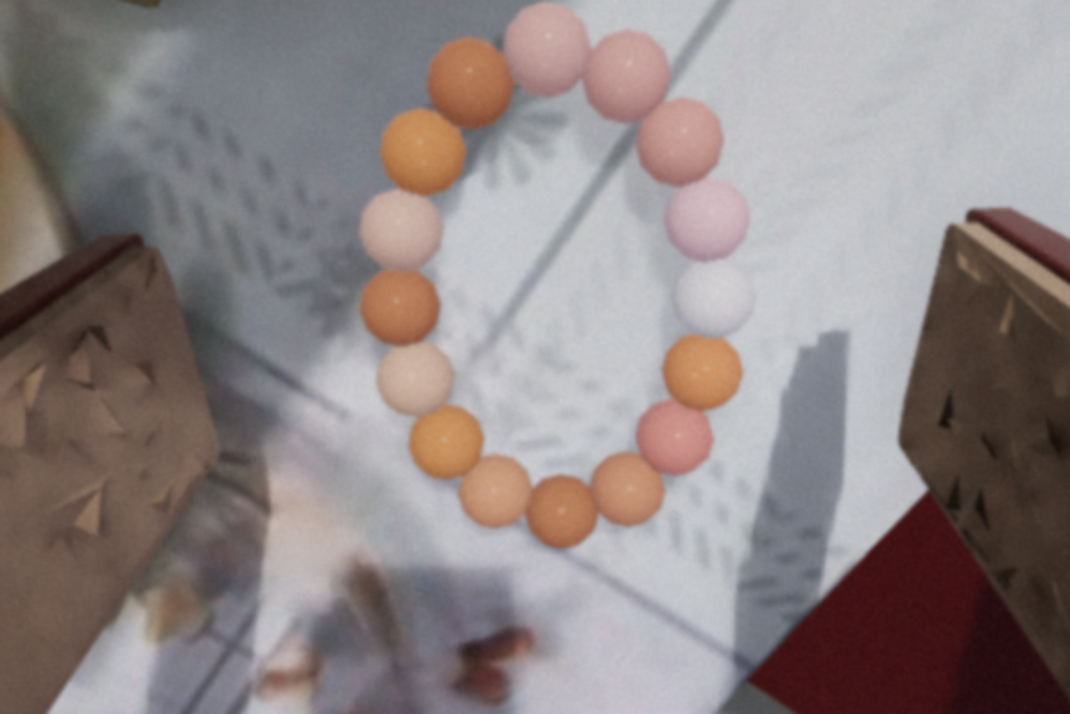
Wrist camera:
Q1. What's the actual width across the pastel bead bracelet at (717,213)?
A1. 1.6 inches.

